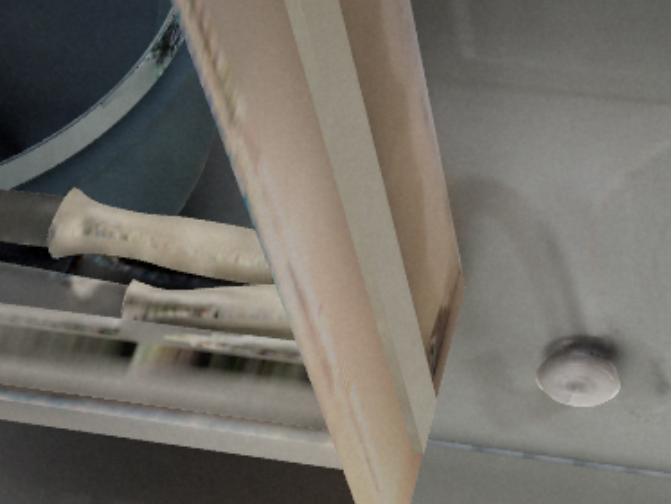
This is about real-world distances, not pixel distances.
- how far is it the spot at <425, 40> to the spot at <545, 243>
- 137 millimetres.
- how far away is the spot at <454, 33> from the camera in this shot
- 655 millimetres.
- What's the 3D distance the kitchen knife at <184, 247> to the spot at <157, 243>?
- 14 millimetres.
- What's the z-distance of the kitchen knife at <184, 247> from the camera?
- 798 millimetres.
